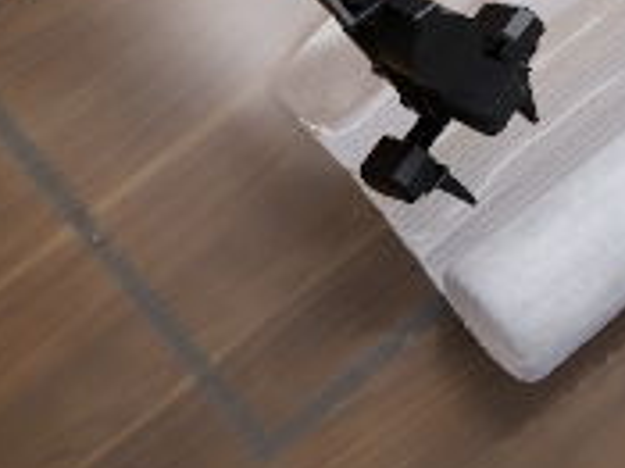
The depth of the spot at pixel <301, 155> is 128cm.
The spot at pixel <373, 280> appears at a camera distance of 127cm.
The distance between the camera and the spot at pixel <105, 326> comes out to 125cm.
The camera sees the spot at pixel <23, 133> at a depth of 126cm.
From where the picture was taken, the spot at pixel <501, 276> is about 116cm away.
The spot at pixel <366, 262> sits 127cm from the camera.
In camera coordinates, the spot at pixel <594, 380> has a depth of 127cm.
